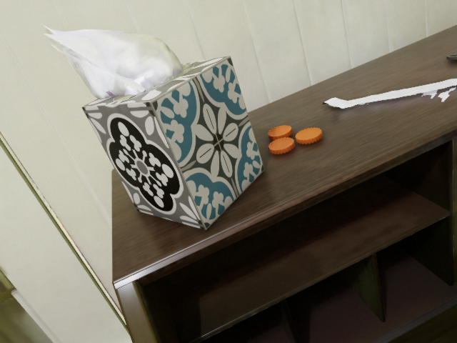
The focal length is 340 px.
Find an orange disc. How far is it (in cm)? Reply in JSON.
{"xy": [274, 148], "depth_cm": 41.2}
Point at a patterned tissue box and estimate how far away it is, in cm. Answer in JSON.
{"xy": [168, 122], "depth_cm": 27.8}
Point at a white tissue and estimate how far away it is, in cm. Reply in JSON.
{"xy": [378, 97], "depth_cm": 44.6}
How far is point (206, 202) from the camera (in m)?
0.319
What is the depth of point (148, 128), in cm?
28.5
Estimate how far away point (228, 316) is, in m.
0.379
